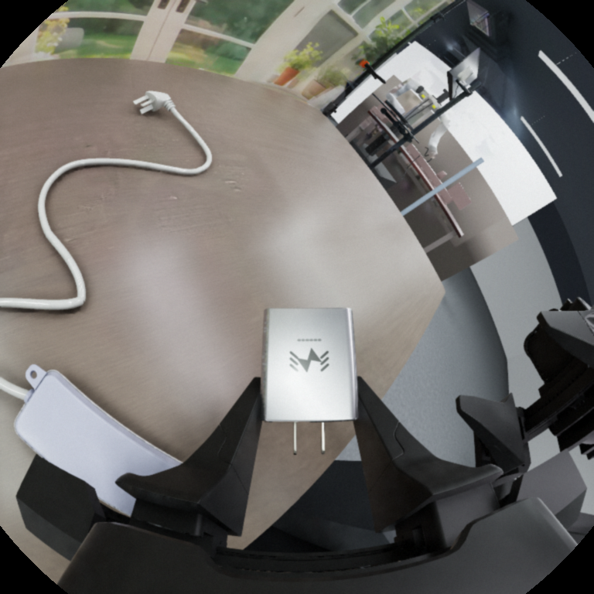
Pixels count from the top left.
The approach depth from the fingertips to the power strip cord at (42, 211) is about 0.06 meters.
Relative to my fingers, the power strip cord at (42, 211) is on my left.
